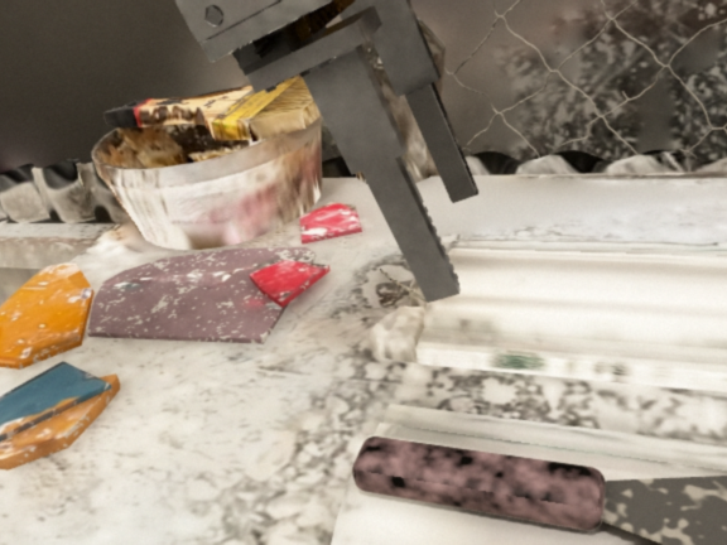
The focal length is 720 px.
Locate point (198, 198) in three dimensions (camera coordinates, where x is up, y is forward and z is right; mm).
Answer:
(57, 545, -126)

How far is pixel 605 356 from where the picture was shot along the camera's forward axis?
0.380 meters

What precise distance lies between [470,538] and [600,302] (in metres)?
0.168

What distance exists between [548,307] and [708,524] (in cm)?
15.8

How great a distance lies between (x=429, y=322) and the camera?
420mm

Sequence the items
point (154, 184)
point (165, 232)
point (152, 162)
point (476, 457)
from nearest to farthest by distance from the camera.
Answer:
point (476, 457), point (154, 184), point (165, 232), point (152, 162)

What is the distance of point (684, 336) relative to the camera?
37.4cm

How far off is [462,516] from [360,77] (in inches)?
7.02

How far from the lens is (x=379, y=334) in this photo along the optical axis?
42.5 cm

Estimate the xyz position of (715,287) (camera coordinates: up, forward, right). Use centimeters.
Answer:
(-0.8, 39.1, 18.5)

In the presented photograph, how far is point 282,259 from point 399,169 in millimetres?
309

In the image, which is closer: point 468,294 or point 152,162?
point 468,294

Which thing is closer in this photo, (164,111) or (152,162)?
(164,111)

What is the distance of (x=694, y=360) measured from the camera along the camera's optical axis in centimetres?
36.7

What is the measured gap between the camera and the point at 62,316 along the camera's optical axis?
51.4 cm

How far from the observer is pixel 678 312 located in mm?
383

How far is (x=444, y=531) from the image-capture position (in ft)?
0.954
